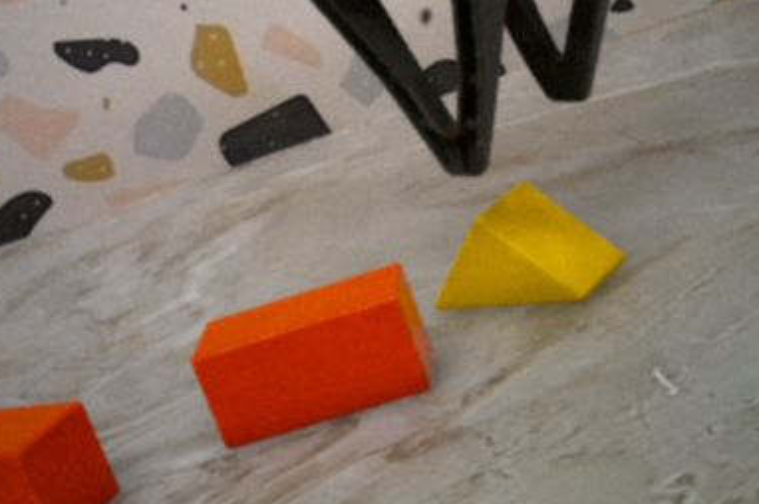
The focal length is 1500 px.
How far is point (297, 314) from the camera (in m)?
0.405
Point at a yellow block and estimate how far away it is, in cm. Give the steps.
Position in the image: (511, 247)
Edges: (467, 234), (561, 303)
Size in the image = √((561 - 467)² + (303 - 234)²) = 117 px
Actual size ≈ 3.4 cm
Distance = focal length · actual size / size in the image = 1500 · 3.4 / 117 = 43.6 cm
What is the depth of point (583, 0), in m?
0.429
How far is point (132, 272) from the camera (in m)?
0.626
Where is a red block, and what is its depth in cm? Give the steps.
Position in the image: (342, 334)
Edges: (202, 392), (423, 323)
Size in the image = √((423 - 202)² + (392 - 323)²) = 232 px
Actual size ≈ 6.2 cm
Distance = focal length · actual size / size in the image = 1500 · 6.2 / 232 = 40.1 cm
